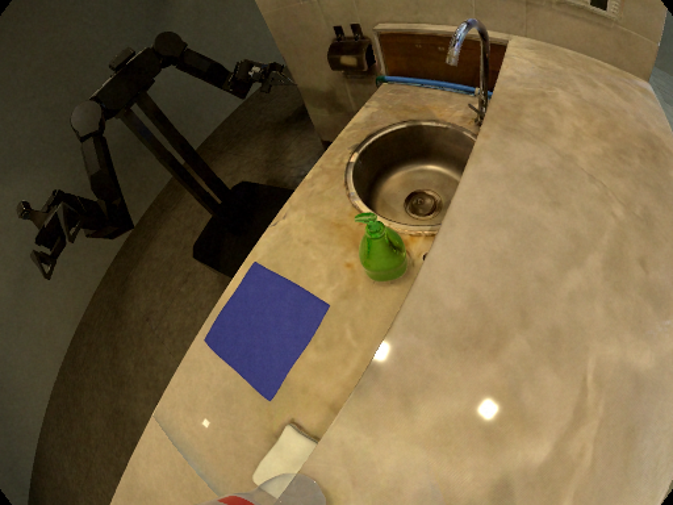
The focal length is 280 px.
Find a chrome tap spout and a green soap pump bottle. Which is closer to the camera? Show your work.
Chrome tap spout: pixel (467, 25), depth ≈ 37.9 cm
Green soap pump bottle: pixel (392, 254), depth ≈ 47.2 cm
Compare the depths: 37.9 < 47.2
Closer: chrome tap spout
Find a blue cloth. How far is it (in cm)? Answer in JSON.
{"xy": [268, 305], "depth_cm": 59.7}
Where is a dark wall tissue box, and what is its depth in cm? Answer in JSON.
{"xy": [350, 53], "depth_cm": 84.2}
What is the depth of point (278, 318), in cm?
57.4
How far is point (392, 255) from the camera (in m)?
0.473
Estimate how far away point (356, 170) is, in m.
0.745
